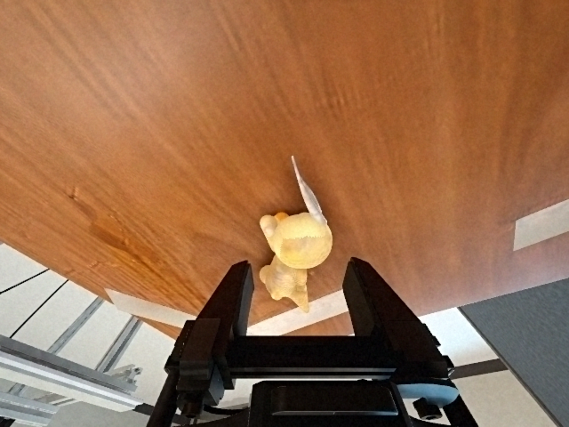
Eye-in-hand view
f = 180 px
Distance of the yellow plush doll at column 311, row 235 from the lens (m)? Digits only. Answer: 0.089
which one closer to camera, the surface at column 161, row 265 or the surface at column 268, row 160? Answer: surface at column 268, row 160
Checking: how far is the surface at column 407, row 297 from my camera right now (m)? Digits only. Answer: 0.156
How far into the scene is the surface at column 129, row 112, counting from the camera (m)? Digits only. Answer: 0.084
